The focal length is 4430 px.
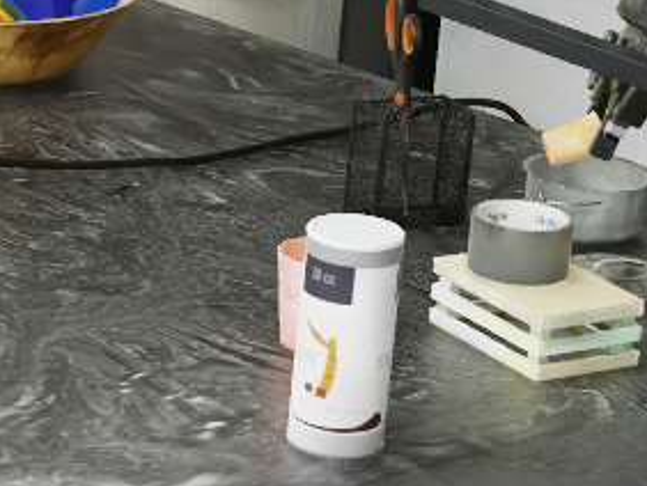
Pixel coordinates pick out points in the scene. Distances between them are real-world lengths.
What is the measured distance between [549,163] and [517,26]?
914mm

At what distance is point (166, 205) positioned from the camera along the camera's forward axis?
4.072m

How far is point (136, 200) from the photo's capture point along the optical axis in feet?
13.374

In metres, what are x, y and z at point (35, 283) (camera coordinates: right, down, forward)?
(-0.249, 0.035, 3.841)

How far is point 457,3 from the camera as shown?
129.12 inches

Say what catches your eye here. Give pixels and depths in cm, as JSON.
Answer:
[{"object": "white canister", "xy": [324, 400], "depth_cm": 349.7}, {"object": "slatted stand", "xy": [590, 292], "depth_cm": 376.8}]

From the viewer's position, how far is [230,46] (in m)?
4.577

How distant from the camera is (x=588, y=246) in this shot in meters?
4.070

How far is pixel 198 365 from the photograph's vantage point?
368.5cm

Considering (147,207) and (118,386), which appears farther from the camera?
(147,207)

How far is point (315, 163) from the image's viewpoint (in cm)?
422.9

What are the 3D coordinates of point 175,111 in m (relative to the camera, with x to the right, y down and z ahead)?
(-0.145, -0.129, 4.348)

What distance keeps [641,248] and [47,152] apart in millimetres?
571

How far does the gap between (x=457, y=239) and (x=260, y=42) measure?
2.019 ft

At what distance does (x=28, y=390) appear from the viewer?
359.4 cm

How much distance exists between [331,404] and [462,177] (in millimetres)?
618
